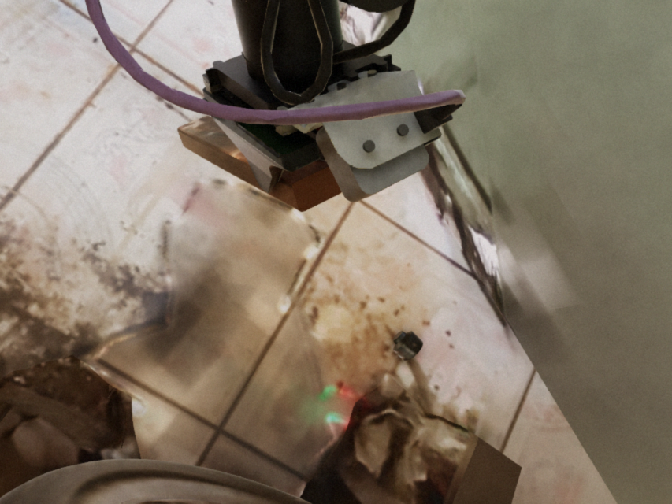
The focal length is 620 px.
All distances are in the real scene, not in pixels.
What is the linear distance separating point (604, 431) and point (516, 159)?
336 millimetres

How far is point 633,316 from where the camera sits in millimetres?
574

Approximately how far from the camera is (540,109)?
0.546 m

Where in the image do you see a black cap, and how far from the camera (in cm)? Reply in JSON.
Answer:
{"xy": [410, 343], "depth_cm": 68.7}

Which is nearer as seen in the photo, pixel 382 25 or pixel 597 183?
pixel 597 183

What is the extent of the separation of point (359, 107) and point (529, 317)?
20.99 inches

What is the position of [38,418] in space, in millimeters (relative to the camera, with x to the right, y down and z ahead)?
(-263, 147, 552)

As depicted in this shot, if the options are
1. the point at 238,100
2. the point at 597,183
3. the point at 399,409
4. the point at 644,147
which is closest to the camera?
the point at 238,100

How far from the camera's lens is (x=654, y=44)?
0.430m

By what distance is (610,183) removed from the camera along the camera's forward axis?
520mm

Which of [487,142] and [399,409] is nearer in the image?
[487,142]

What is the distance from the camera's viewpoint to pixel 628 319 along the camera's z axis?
58.0 cm

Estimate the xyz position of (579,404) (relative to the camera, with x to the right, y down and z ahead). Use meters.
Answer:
(0.284, 0.177, 0.714)

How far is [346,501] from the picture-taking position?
0.626 metres

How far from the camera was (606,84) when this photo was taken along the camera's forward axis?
478mm

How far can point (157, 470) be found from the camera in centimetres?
51.1

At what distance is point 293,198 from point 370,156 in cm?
13.4

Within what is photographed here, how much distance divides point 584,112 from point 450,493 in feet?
1.333
